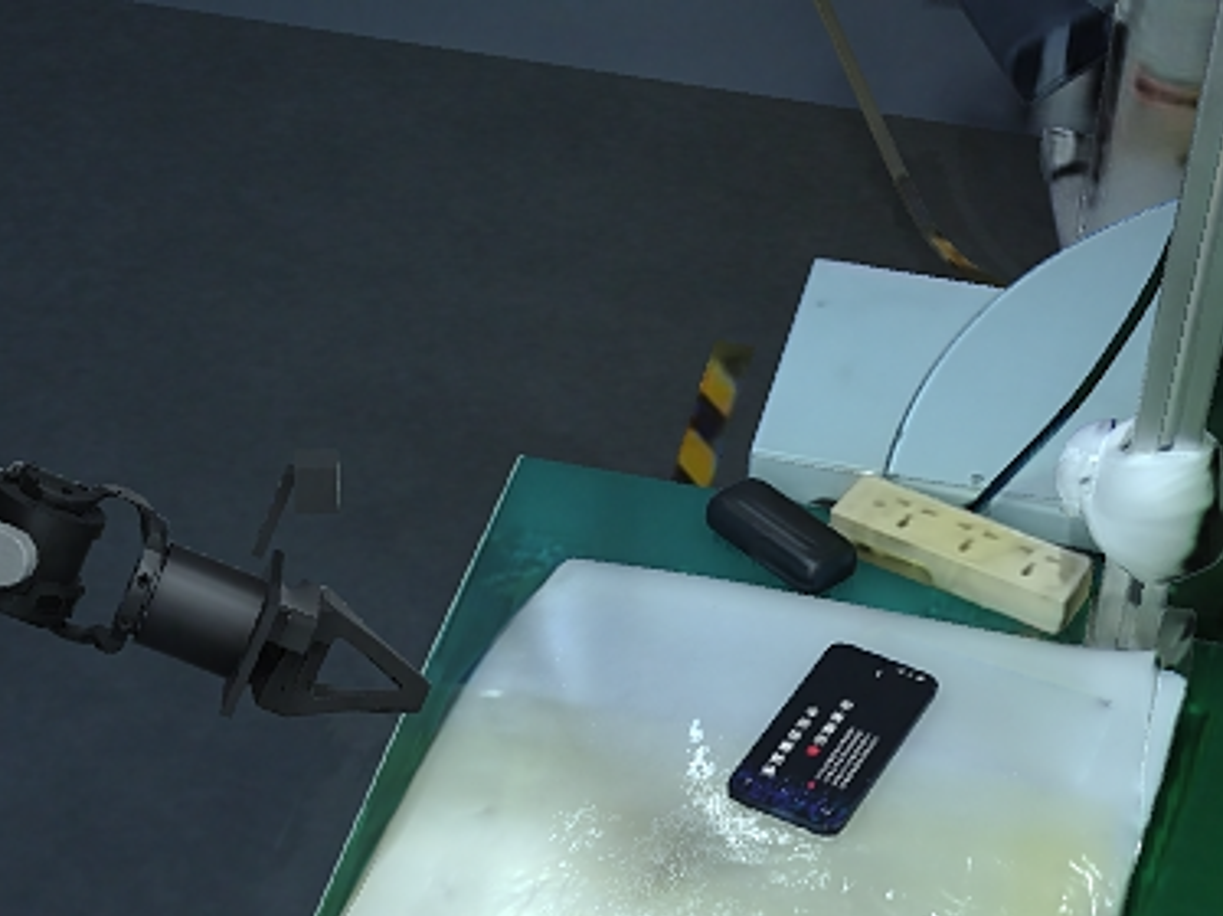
### If I'm looking through this camera, how far away is the beige power strip at (1044, 577)?
1) 11 feet
2) 6 feet
3) 21 feet
2

